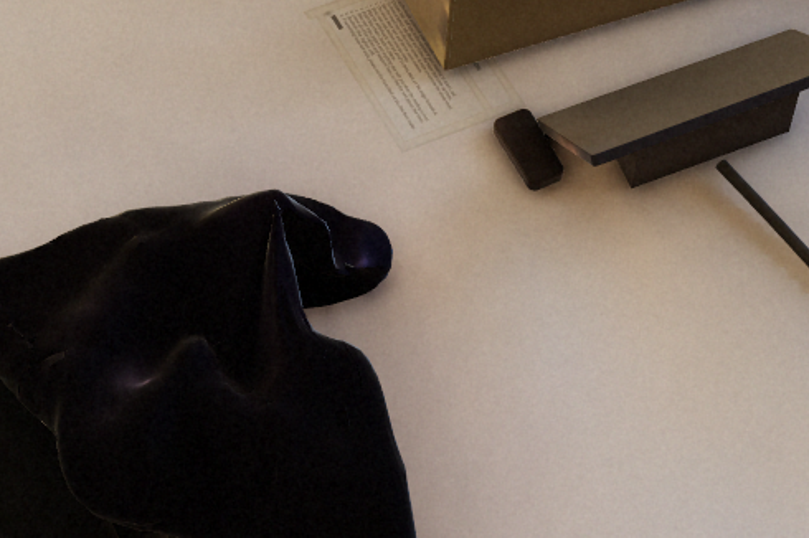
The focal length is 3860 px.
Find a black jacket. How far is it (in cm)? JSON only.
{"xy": [246, 413], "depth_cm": 319.4}
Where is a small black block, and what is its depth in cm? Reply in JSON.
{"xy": [527, 131], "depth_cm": 353.6}
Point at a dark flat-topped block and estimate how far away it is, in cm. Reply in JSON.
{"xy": [737, 84], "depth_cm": 350.0}
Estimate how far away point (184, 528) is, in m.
3.223
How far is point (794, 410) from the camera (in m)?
3.360
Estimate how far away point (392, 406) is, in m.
3.355
